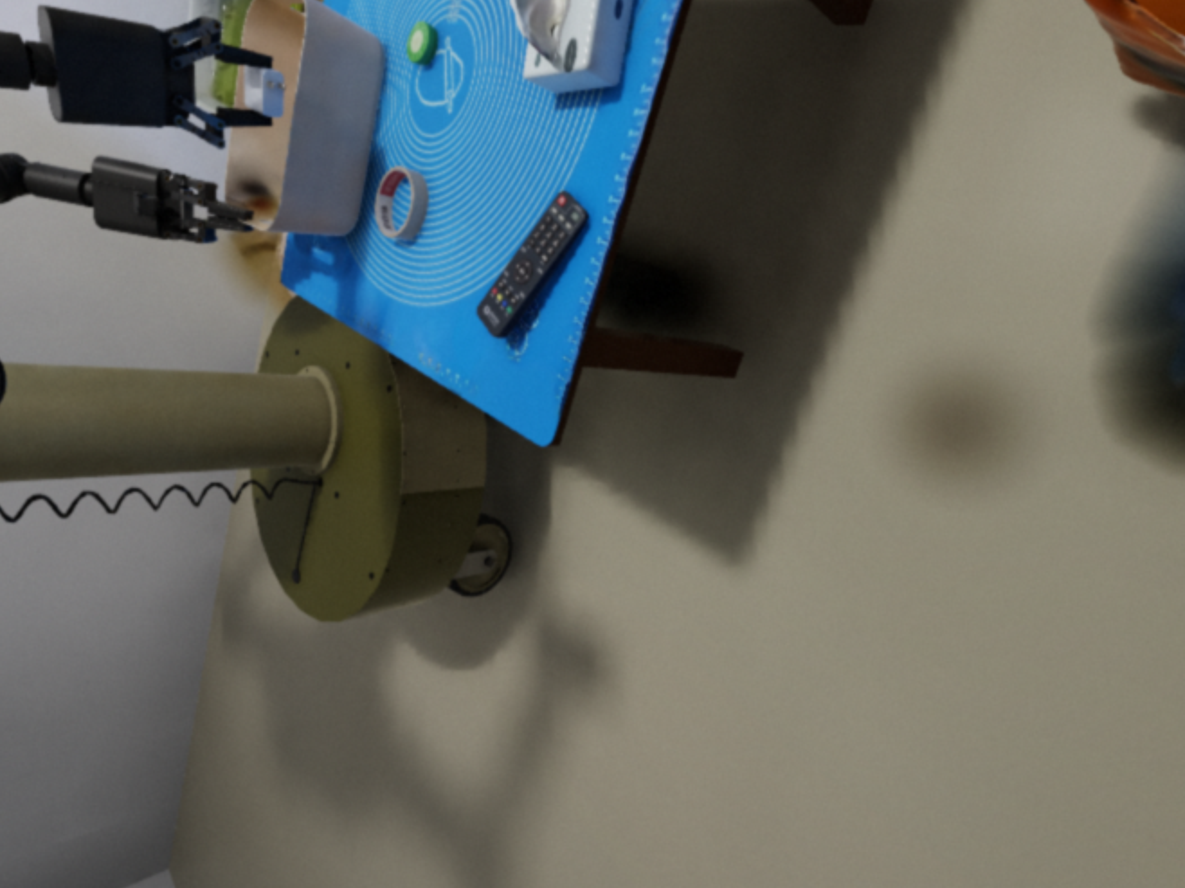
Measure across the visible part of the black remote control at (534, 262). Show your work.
True size ≈ 15.3 cm
Opposite edges: (487, 329), (577, 203)
Size in the image = √((577 − 487)² + (329 − 203)²) = 155 px
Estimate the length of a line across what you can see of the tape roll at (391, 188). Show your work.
True size ≈ 8.2 cm
Opposite edges: (393, 237), (410, 169)
Size in the image = √((410 − 393)² + (237 − 169)²) = 70 px
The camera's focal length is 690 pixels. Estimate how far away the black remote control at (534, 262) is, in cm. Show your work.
Distance from the camera = focal length × true size / size in the image = 690 × 15.3 / 155 = 68.1 cm
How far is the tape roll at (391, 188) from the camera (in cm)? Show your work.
Distance from the camera = focal length × true size / size in the image = 690 × 8.2 / 70 = 80.8 cm
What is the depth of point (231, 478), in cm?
237.6
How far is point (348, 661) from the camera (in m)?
1.846
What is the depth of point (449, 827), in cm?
153.5
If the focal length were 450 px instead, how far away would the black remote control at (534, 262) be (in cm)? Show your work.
Distance from the camera = focal length × true size / size in the image = 450 × 15.3 / 155 = 44.4 cm
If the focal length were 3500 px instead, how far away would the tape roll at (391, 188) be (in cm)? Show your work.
Distance from the camera = focal length × true size / size in the image = 3500 × 8.2 / 70 = 410.0 cm
